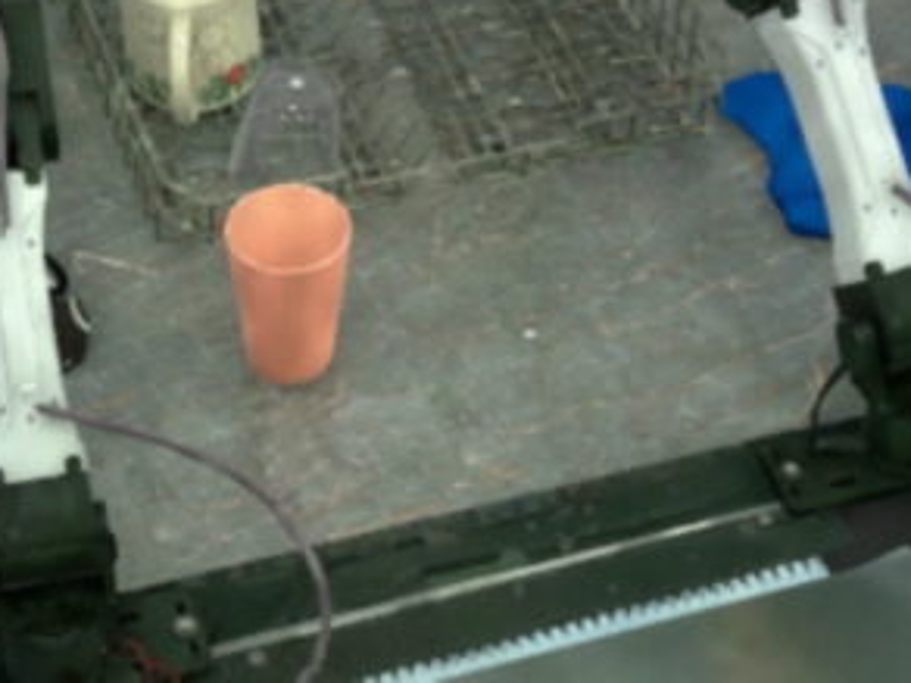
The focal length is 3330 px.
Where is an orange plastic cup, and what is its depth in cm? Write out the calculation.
Position in the image: (291, 297)
Edges: (288, 184), (288, 382)
Size in the image = 382 - 184 = 198 px
True size ≈ 14.5 cm
Distance from the camera = focal length × true size / size in the image = 3330 × 14.5 / 198 = 243.9 cm
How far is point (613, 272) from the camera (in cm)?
249.0
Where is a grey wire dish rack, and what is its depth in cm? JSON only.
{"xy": [382, 191], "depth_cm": 247.9}
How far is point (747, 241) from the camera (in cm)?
251.8
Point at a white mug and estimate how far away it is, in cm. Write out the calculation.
Position in the image: (188, 10)
Edges: (125, 25), (255, 14)
Size in the image = √((255 - 125)² + (25 - 14)²) = 130 px
True size ≈ 10.1 cm
Distance from the camera = focal length × true size / size in the image = 3330 × 10.1 / 130 = 258.7 cm
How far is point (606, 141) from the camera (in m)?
2.522
